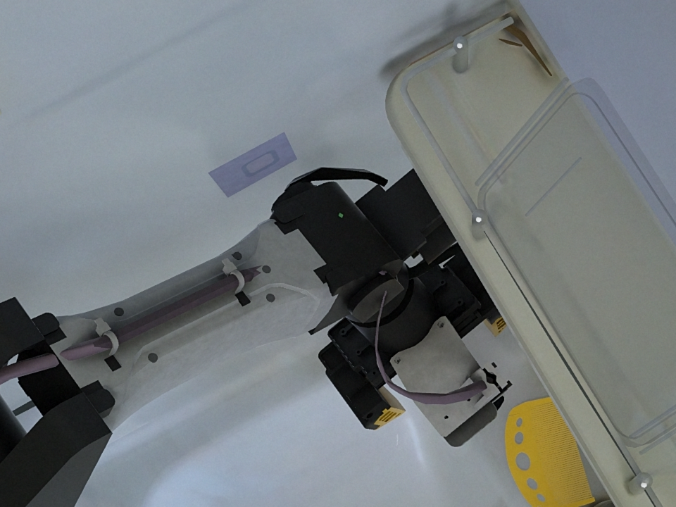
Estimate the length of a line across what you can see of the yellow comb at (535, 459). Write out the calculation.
Physical size ≈ 5.5 cm
Edges: (509, 468), (577, 446)
Size in the image = √((577 − 509)² + (468 − 446)²) = 71 px
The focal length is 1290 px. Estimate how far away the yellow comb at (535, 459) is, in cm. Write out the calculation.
Depth = focal length × physical size / size in the image = 1290 × 5.5 / 71 = 99.9 cm
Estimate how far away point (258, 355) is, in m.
1.040
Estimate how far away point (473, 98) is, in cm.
77.2
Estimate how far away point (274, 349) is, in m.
1.042
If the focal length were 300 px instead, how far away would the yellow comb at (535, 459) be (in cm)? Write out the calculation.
Depth = focal length × physical size / size in the image = 300 × 5.5 / 71 = 23.2 cm
